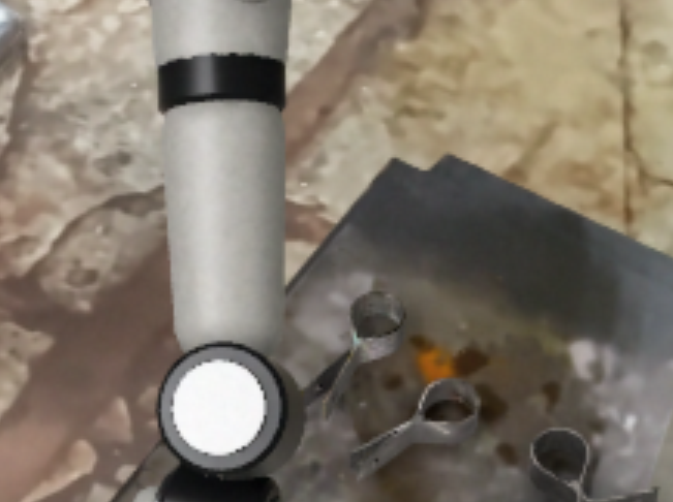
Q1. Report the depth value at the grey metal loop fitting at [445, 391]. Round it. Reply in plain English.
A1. The camera sees the grey metal loop fitting at [445, 391] at a depth of 1.5 m.

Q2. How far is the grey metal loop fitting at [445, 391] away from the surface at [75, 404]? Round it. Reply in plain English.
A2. The segment joining the grey metal loop fitting at [445, 391] and the surface at [75, 404] has a length of 1.0 m.

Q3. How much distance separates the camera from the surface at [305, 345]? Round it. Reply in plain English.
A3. The image puts the surface at [305, 345] at a depth of 1.5 m.

